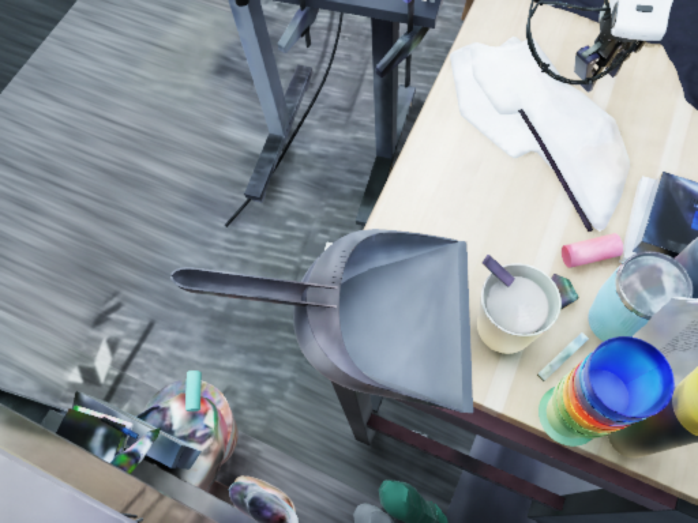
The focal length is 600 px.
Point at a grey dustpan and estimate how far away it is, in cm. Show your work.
Position in the image: (360, 313)
Opposite edges: (177, 269), (470, 328)
Apparent span = sqrt((470 - 177)**2 + (328 - 269)**2) = 299 px
Physical span ~ 34.7 cm
Depth = focal length * physical span / apparent span = 600 * 34.7 / 299 = 69.6 cm
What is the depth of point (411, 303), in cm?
74.5
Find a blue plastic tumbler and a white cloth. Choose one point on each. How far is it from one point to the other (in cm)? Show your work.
Blue plastic tumbler: at (640, 383), depth ~ 67.0 cm
White cloth: at (543, 125), depth ~ 100.9 cm
Difference in the image plane ~ 36.2 cm
Depth difference = 100.9 - 67.0 = 33.9 cm
Straight-line distance = sqrt(difference in the image plane**2 + depth difference**2) = sqrt(36.2**2 + 33.9**2) = 49.6 cm
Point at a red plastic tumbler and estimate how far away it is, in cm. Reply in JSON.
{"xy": [589, 420], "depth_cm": 66.6}
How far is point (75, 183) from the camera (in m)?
2.237
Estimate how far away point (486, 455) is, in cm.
177.0
